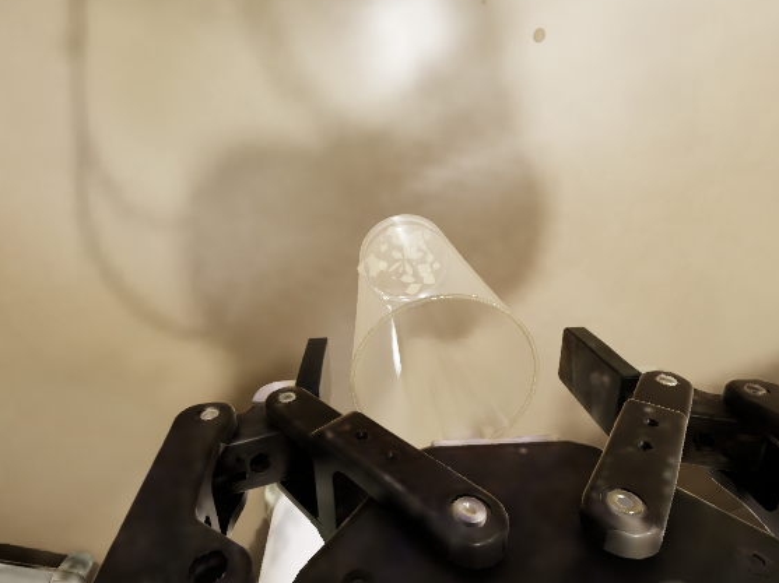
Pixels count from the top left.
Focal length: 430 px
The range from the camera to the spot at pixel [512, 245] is 31.0 cm.
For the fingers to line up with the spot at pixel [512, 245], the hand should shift 7.8 cm right.
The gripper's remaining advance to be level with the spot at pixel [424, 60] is 14.2 cm.
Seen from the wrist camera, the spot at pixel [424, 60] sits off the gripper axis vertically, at 11.8 cm up.
